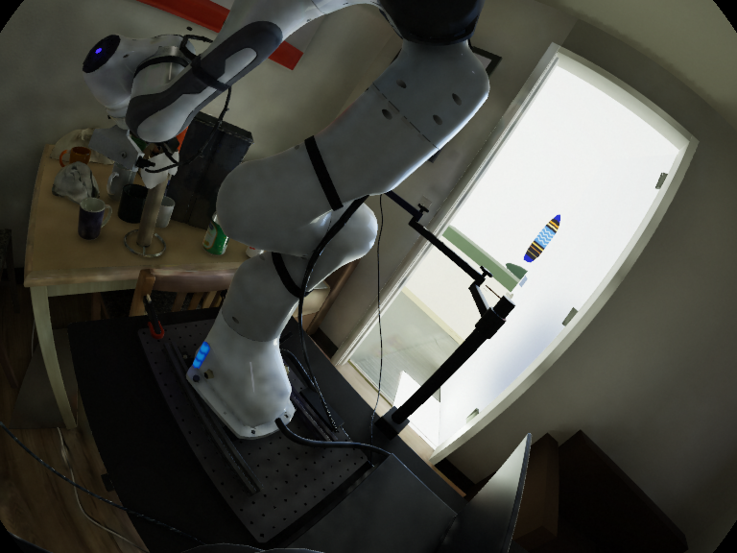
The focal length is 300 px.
### What's the camera's distance to the crumpled white-grey cloth @ [68, 178]? Round it.
0.58 m

### Give me the depth of the thin dark panel @ [475, 520]. Round it.
0.30 m

### I want the one farther from the camera, the dark purple mug @ [91, 220] or pixel [514, 111].
Pixel [514, 111]

### Depth of pixel [515, 545] from the viewer? Round it.
0.50 m

### Check whether the distance from the camera to pixel [122, 511] is below 0.38 m. Write 1 for yes and 0 for no.
0

### Estimate the distance between the camera and pixel [148, 236]. Round it.
0.68 m

### Could you work out the distance between pixel [104, 347] and pixel [514, 111]? Round it.
1.85 m

